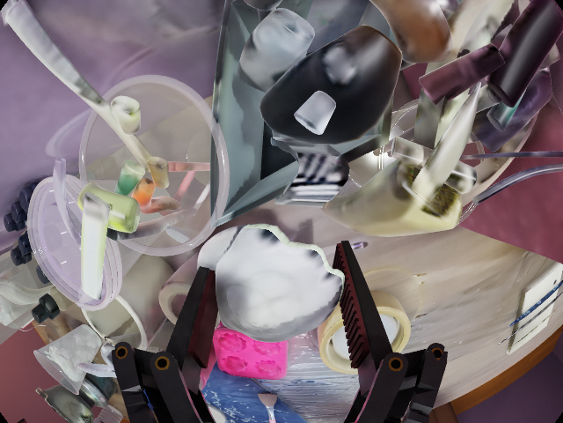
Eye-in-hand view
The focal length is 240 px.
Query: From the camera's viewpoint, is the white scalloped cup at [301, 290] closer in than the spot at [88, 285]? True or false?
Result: false
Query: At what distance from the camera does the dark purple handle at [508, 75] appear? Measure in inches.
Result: I'd estimate 1.3 inches.
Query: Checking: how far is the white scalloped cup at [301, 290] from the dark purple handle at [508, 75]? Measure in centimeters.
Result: Around 11.4 centimeters, point to point.
